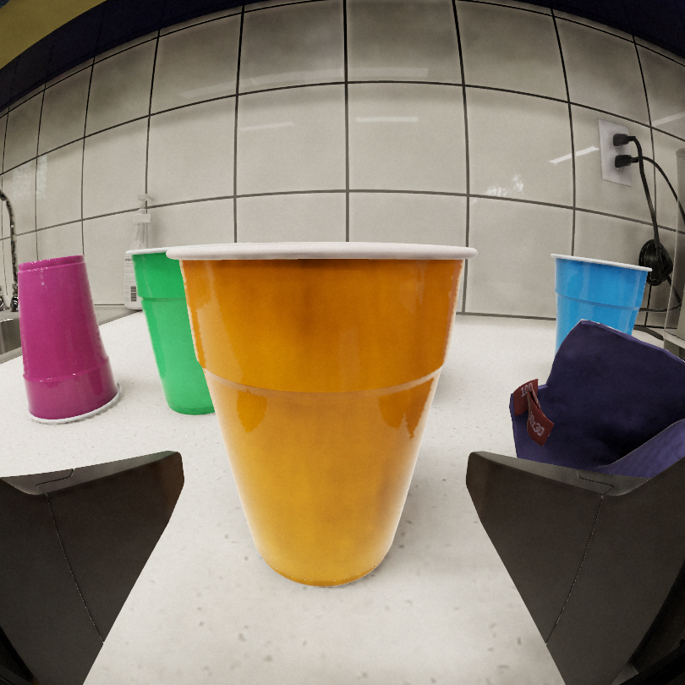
If you measured straight from the wall socket at x=607, y=167 to the clear soap pump bottle at x=139, y=242 with a ruler, what would you get, in mm? Leave out the unit. Answer: 873
Which is nearer to the camera, would you say: the orange cup at x=369, y=333 or the wall socket at x=607, y=167? Answer: orange cup
Which is nearer in depth, the clear soap pump bottle at x=139, y=242 or the purple cup at x=63, y=325? Answer: purple cup
Which of the spot at pixel x=389, y=265 and the bundled power cord at x=649, y=259 is at the front, depth-wise? Answer: spot at pixel x=389, y=265
Depth of the spot at pixel x=216, y=189 from the viewer, in mm? Leave out the unit. Answer: 588
